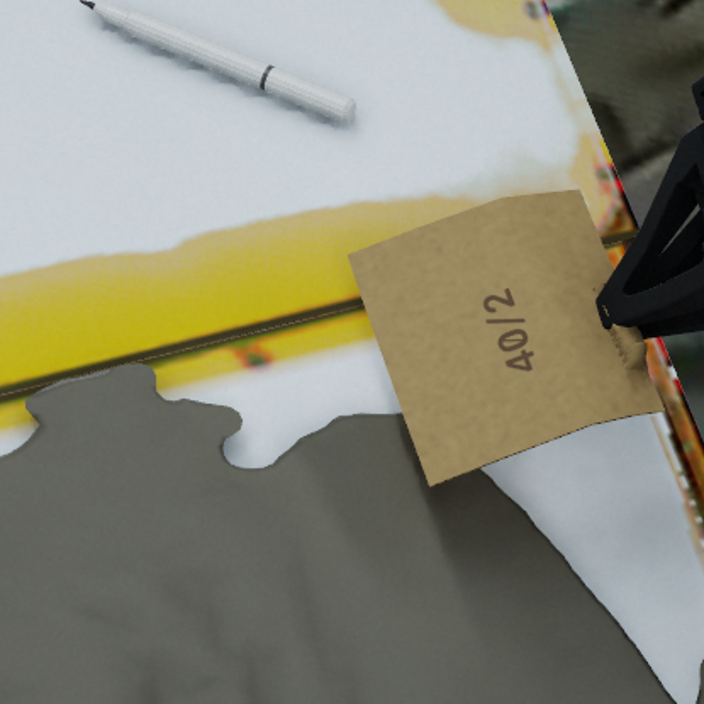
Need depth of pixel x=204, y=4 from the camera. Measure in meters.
1.72m.
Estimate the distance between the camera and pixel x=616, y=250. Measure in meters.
1.64m.
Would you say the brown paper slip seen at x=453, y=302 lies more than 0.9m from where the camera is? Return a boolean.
True
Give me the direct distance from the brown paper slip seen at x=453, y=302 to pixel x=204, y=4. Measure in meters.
0.25m.
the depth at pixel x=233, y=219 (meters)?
1.66m.
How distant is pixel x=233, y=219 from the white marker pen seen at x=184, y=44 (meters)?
0.09m.
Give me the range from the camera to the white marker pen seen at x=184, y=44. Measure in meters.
1.70m.
